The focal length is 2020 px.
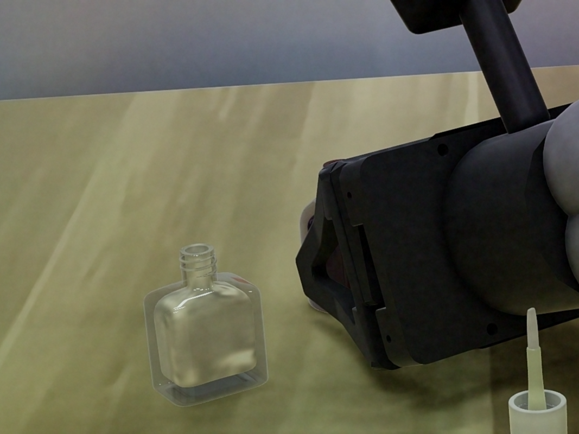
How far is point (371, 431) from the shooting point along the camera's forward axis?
618 mm

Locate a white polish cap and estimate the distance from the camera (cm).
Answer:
[548,414], 55.1 cm

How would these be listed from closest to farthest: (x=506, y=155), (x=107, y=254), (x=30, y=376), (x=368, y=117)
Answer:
1. (x=506, y=155)
2. (x=30, y=376)
3. (x=107, y=254)
4. (x=368, y=117)

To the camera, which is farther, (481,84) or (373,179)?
(481,84)

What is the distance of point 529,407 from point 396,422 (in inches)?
2.90

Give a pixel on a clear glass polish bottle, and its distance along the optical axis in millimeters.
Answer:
(230, 352), 648 millimeters

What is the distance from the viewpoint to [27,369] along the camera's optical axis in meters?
0.689

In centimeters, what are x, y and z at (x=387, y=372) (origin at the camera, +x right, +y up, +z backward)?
(3.2, -5.1, -66.0)

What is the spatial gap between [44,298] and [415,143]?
0.180 m

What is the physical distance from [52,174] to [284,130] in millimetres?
113

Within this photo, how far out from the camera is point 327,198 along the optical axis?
634mm

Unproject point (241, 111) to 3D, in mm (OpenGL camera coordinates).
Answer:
(-23, 51, -981)

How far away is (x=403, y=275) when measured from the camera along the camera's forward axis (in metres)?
0.606

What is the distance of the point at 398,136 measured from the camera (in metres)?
0.918

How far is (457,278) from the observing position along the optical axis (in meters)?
0.615

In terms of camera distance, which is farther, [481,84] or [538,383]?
[481,84]

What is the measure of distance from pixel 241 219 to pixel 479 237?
237 millimetres

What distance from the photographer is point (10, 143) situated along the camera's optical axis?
961mm

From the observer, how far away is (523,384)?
0.642 metres
